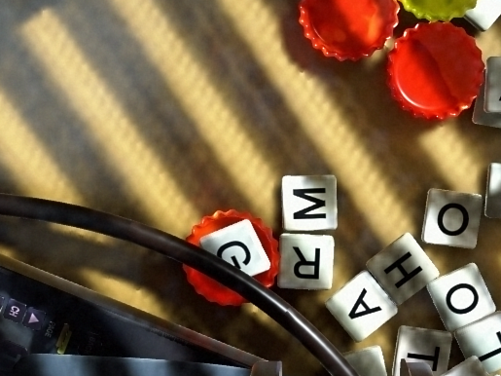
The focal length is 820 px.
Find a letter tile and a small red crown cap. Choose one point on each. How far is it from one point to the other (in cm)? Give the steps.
Letter tile: pixel (356, 310), depth ≈ 28.3 cm
Small red crown cap: pixel (353, 30), depth ≈ 27.7 cm
Difference in the image plane ≈ 9.5 cm
Depth difference = 28.3 - 27.7 = 0.6 cm
Total distance = sqrt(difference in the image plane^2 + depth difference^2) = sqrt(9.5^2 + 0.6^2) = 9.5 cm
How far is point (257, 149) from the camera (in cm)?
28.2
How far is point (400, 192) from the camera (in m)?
0.28
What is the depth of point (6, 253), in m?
0.28
